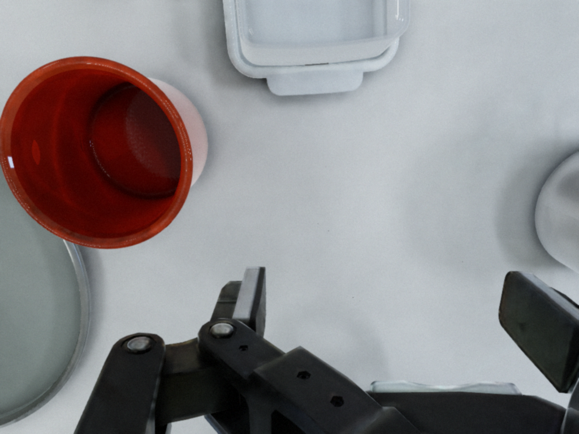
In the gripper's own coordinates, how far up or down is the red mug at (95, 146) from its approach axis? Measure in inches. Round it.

Move the gripper 1 in up.

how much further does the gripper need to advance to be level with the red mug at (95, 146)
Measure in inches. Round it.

5 in in the pointing direction.

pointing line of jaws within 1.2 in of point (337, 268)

No

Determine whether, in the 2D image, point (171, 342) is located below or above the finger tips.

Point (171, 342) appears below the finger tips in the 2D image.

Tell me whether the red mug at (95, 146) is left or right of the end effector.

Hmm, left.

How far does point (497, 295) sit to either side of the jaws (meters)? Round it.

Around 0.12 m to the right.

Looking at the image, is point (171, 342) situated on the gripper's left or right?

Left, that's it.

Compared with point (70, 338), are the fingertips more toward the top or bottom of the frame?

The fingertips are nearer the top of the frame than point (70, 338).

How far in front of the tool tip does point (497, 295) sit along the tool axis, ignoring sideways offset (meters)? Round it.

Point (497, 295): 0.14 m.

